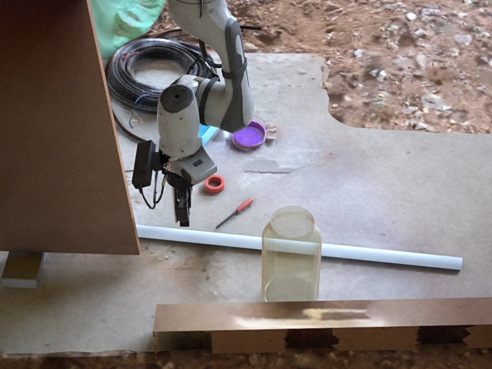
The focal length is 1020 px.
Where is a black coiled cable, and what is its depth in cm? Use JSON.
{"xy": [118, 88], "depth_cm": 268.7}
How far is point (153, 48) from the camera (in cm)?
280.2
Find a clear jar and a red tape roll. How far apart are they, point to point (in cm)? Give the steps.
Clear jar: pixel (289, 252), depth: about 204.2 cm
Red tape roll: pixel (211, 191), depth: about 243.6 cm
Gap across the image: about 20.8 cm
Depth gap = 243.6 - 204.2 = 39.4 cm
Straight-line distance = sqrt(gap across the image^2 + depth gap^2) = sqrt(20.8^2 + 39.4^2) = 44.6 cm
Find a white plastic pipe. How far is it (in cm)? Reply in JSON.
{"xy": [427, 262], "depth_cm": 225.8}
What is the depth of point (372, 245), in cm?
232.2
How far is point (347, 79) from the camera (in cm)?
274.3
